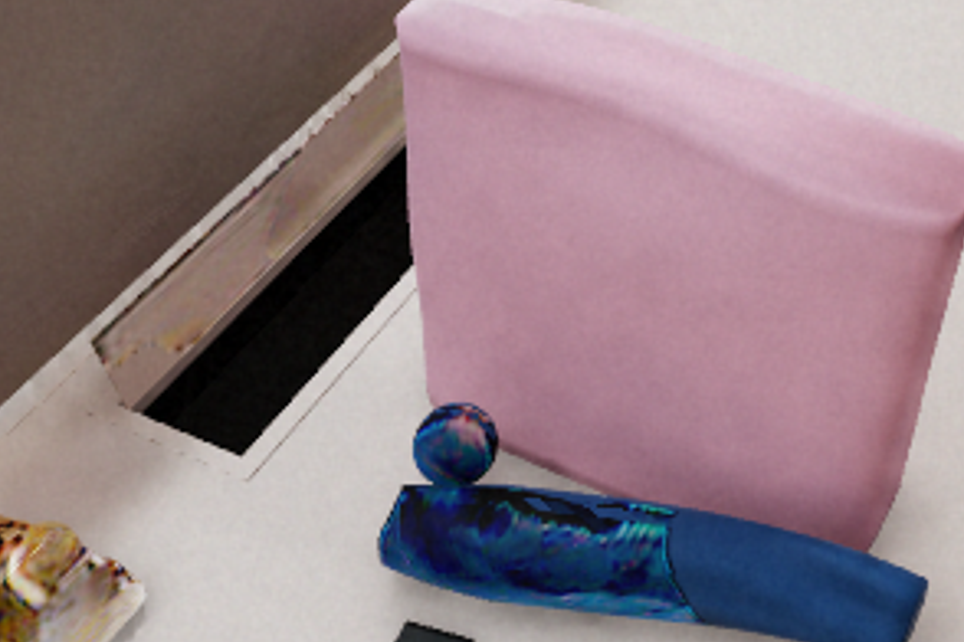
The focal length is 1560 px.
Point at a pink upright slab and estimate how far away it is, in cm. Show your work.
Position in the image: (650, 329)
Endpoints: (409, 200), (937, 340)
Span in pixels = √((937 - 409)² + (340 - 200)²) = 546 px
Real span ≈ 31.0 cm
Distance from the camera = focal length · real span / span in pixels = 1560 · 31.0 / 546 = 88.6 cm
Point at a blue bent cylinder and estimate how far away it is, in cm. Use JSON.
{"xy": [785, 578], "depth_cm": 84.9}
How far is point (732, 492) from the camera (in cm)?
89.3
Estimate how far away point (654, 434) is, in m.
0.895
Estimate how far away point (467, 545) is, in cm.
85.0
